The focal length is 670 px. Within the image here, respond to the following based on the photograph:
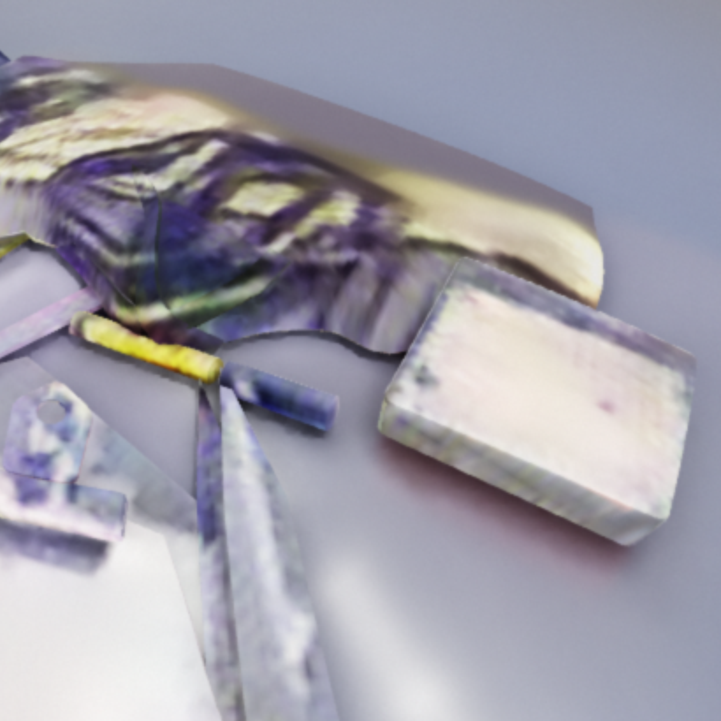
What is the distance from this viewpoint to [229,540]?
0.665ft

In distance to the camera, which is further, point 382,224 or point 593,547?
point 382,224

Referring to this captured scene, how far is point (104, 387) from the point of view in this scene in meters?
0.257

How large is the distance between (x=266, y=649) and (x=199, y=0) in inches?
25.42

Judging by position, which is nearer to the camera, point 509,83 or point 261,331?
point 261,331

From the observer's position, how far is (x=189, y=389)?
0.260 m

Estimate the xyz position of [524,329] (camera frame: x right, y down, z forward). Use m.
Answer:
(0.065, -0.013, 0.261)

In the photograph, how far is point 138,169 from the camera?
0.323 meters

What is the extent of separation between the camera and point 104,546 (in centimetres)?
20.3

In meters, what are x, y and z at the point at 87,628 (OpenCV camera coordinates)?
(-0.083, 0.082, 0.182)

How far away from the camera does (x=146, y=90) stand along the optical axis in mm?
388

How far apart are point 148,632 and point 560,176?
346 mm

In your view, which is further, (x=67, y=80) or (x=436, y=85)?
(x=436, y=85)

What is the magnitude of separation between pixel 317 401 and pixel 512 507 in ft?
0.263

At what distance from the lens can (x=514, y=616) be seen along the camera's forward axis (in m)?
0.205

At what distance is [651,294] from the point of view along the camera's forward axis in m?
0.326

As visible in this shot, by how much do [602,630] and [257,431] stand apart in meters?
0.143

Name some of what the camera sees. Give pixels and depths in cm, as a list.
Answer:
- small box (528, 401): 23.4 cm
- yellow marker pen (81, 326): 26.6 cm
